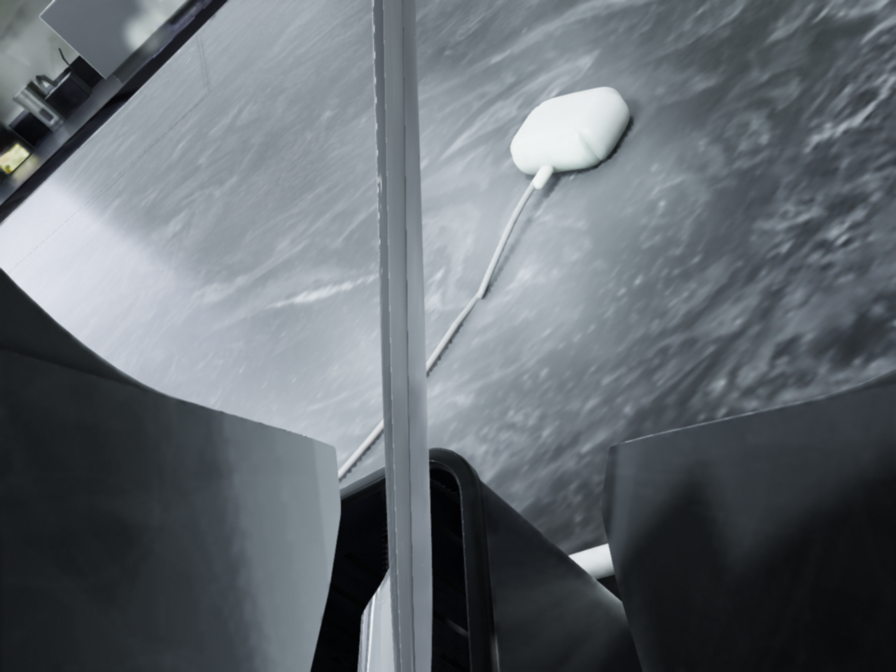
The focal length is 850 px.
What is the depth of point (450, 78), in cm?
58.4
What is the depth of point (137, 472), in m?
0.05
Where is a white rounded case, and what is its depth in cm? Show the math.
Position in the image: (562, 122)
Edges: (513, 158), (627, 107)
Apparent size = √((627 − 513)² + (158 − 107)²) = 125 px
True size ≈ 5.9 cm
Distance = focal length × true size ÷ apparent size = 850 × 5.9 ÷ 125 = 40.1 cm
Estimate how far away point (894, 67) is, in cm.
30.8
